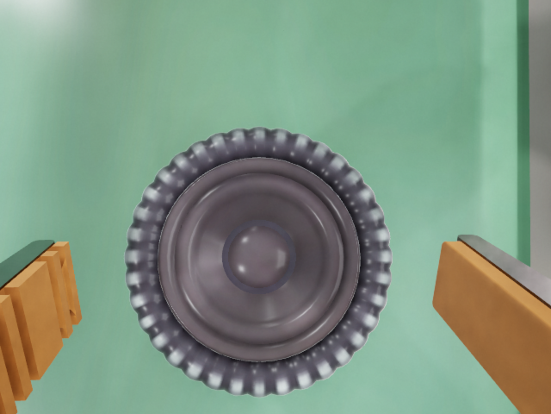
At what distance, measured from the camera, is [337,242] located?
0.281 feet

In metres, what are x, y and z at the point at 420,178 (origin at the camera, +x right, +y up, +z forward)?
(0.067, 0.013, 0.180)

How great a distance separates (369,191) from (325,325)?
1.21 inches

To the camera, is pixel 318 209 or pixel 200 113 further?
pixel 200 113

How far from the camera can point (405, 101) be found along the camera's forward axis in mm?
184

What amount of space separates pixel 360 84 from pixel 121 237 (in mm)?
131

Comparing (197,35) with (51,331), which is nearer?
(51,331)

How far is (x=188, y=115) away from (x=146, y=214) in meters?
0.105

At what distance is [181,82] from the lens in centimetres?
17.8

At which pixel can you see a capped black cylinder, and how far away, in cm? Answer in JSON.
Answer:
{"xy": [257, 278], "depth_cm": 8.8}

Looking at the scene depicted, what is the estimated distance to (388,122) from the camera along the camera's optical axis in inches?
7.18

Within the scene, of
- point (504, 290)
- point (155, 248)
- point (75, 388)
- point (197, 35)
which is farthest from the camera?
point (197, 35)

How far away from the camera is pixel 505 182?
182mm

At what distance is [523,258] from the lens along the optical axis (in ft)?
0.584

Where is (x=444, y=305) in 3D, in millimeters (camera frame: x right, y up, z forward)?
(31, -18, 72)

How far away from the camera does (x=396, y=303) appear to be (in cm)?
17.2

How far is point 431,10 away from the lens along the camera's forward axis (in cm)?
19.1

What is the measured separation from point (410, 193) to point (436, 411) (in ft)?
0.312
